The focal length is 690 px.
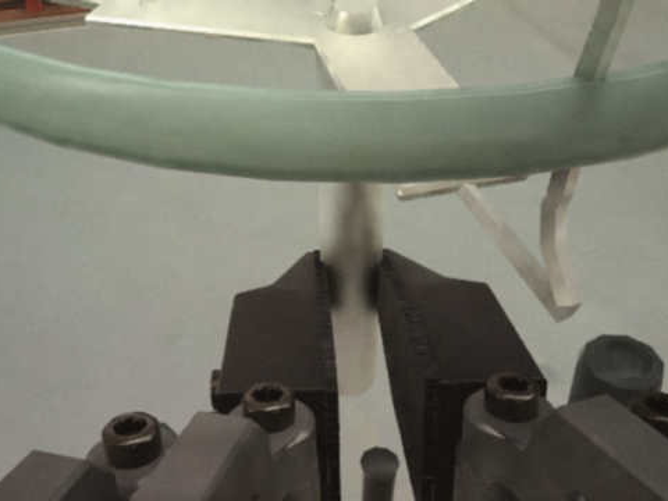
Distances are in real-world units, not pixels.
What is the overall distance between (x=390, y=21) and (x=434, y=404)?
50 millimetres

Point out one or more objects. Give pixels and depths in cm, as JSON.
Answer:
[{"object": "coil", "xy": [350, 145], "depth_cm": 4.3}]

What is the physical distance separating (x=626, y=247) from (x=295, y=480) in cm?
41.5

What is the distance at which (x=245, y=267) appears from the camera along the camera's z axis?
0.425 metres

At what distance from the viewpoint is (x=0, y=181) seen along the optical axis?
0.496m

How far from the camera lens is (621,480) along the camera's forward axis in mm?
52

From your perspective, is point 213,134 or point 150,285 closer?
point 213,134

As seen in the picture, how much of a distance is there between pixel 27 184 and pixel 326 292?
455 mm

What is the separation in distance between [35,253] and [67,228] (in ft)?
0.093

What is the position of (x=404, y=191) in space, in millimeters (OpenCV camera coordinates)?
(7, -6, 66)

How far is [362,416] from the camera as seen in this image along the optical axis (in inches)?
13.50

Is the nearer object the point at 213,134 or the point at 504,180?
the point at 213,134

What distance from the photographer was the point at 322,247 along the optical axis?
11.8 cm

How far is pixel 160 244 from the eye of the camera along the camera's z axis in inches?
17.41

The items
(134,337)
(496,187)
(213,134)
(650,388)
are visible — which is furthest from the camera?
(496,187)

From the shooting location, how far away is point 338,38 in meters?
0.090

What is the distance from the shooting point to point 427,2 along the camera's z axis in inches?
3.87

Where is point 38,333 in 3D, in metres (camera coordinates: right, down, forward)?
(-0.167, 0.047, 0.385)
